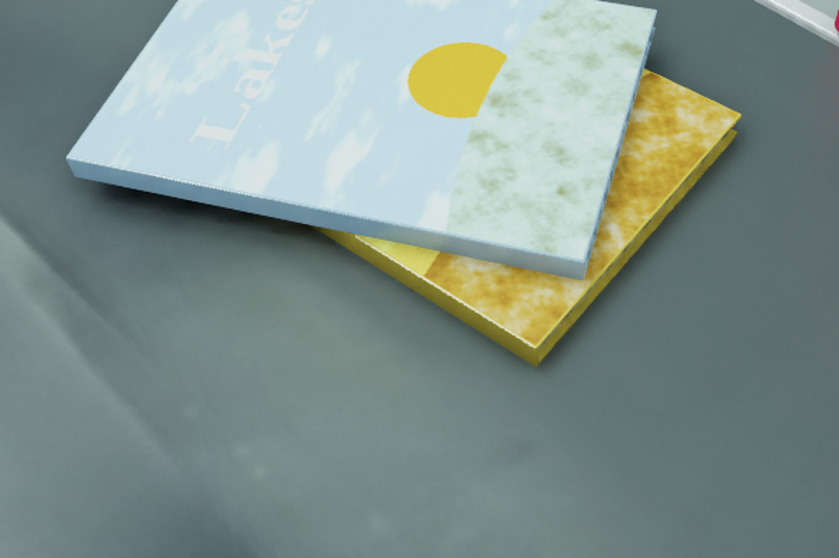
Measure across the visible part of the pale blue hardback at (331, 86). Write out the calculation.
Real size ≈ 21.6 cm
Opposite edges: (144, 48), (621, 145)
Size in the image = √((621 - 144)² + (145 - 48)²) = 487 px
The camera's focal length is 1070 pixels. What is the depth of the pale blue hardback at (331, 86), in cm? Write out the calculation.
Distance = focal length · real size / size in the image = 1070 · 21.6 / 487 = 47.5 cm
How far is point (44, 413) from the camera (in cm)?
38.9
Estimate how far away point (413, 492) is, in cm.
36.8
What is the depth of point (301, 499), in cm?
36.7
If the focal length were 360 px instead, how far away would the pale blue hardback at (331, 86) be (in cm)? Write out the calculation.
Distance = focal length · real size / size in the image = 360 · 21.6 / 487 = 16.0 cm
